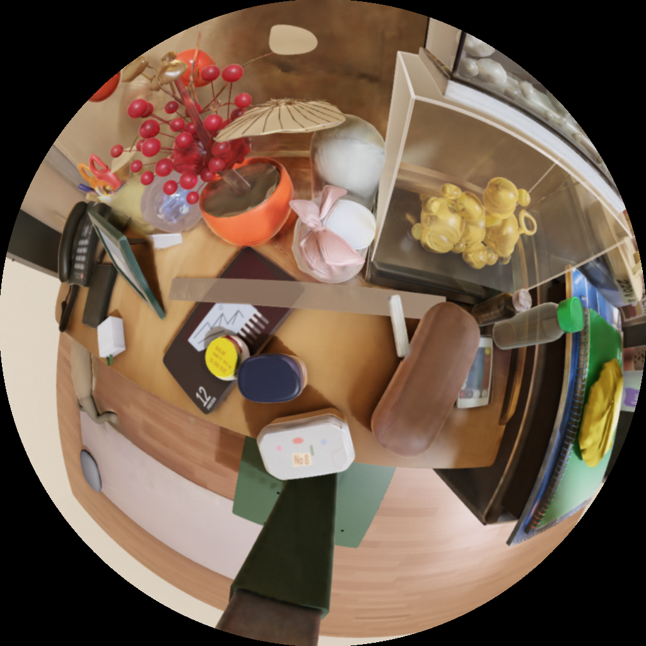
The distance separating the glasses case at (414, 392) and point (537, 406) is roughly 174 mm.
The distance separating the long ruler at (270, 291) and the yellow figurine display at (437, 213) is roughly 179 mm.
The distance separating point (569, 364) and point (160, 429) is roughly 1689 mm.
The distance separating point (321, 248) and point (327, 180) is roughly 83 mm.
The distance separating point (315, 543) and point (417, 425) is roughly 346 mm.
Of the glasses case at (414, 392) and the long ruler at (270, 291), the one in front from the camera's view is the glasses case.
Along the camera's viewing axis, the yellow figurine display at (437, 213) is 125 mm out.
